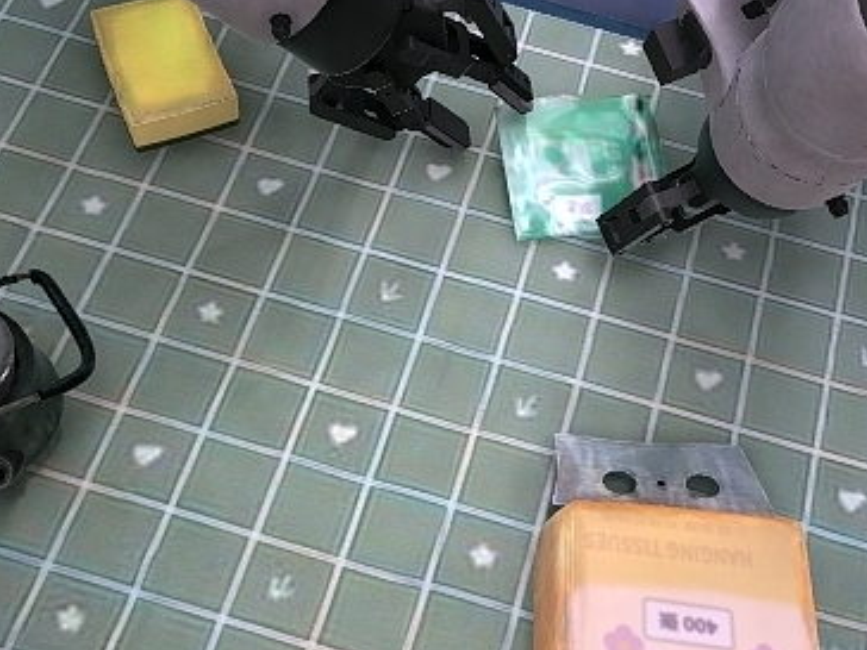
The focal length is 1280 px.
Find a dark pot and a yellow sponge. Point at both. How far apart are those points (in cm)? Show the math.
Dark pot: pixel (29, 420), depth ≈ 66.4 cm
Yellow sponge: pixel (160, 75), depth ≈ 80.4 cm
Offset in the image plane ≈ 21.4 cm
Depth offset = 80.4 - 66.4 = 14.0 cm
Straight-line distance = √(offset in the image plane² + depth offset²) = √(21.4² + 14.0²) = 25.6 cm
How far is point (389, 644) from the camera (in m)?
0.670
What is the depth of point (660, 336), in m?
0.782
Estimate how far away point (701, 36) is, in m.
0.651
